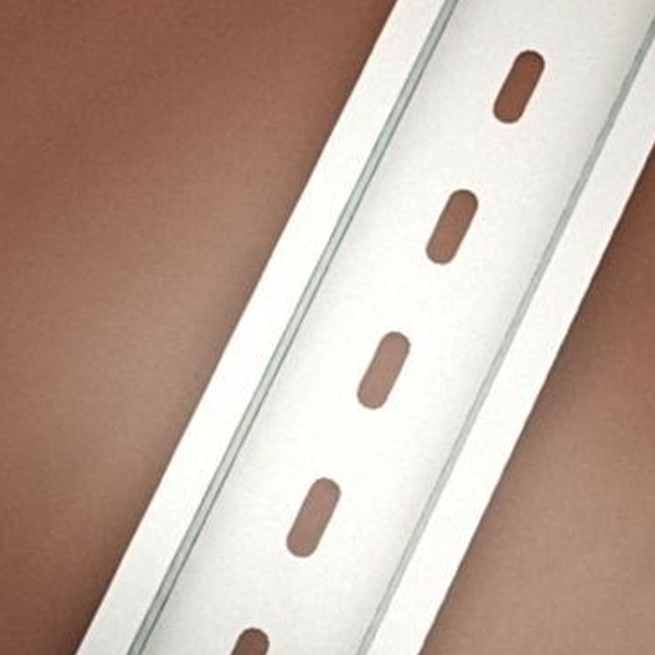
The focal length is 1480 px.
depth reading for the silver rail at pixel column 438, row 144:
18.6 cm
range point column 490, row 42 to the silver rail at pixel column 438, row 144:
1.5 cm
point column 89, row 643 depth (from camera):
16.8 cm
camera range to point column 490, row 42:
18.9 cm
sensor-to-point column 488, row 344 distance:
18.1 cm
depth to point column 281, row 603:
17.5 cm
lens-to-point column 103, row 110 distance:
18.9 cm
